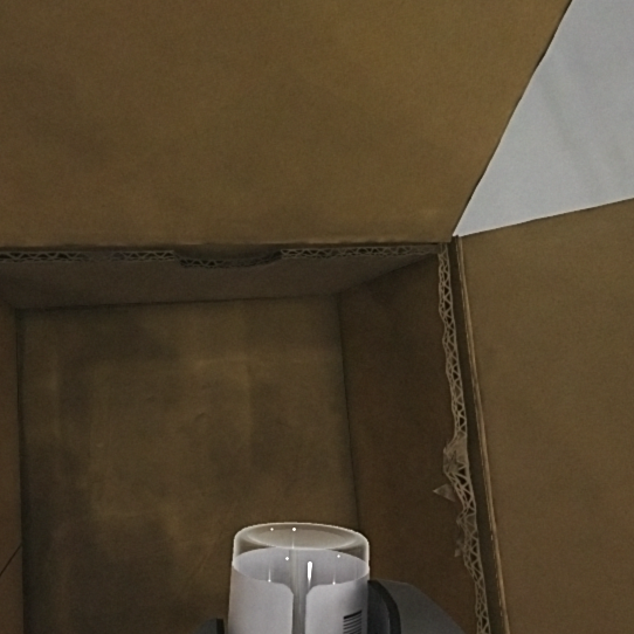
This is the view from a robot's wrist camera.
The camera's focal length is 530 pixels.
Give the 3D distance separating the spot at (470, 364) and the spot at (224, 57). In metres, please. Round it.
0.18 meters.

Give the 3D distance separating the spot at (172, 565) and the spot at (417, 201). In metres, please. Round it.
0.28 meters.

Give the 3D distance separating the spot at (457, 47) and the spot at (172, 539). In metres, please. Round it.
0.33 meters.

Please tell me the depth of the spot at (470, 364) as seen from the camera. In metres, please. Round it.
0.26 meters.

distance camera the spot at (172, 565)
In metres, please. Round it.
0.35 meters.

What is the distance between the camera and the spot at (532, 183), in metres? Round it.
1.30 meters.

